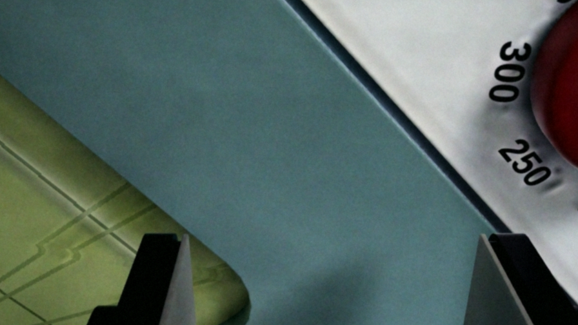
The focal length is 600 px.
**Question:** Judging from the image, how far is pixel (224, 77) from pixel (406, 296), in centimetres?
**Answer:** ~6.8 centimetres

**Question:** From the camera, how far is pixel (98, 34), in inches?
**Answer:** Looks like 4.5 inches.

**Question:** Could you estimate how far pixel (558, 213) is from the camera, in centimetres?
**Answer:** 12.4 centimetres.

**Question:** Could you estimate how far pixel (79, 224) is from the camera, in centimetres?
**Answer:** It's roughly 15.3 centimetres from the lens.

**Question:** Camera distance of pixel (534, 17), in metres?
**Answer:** It's 0.103 metres away.

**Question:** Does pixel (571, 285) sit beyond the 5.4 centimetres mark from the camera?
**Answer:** Yep.

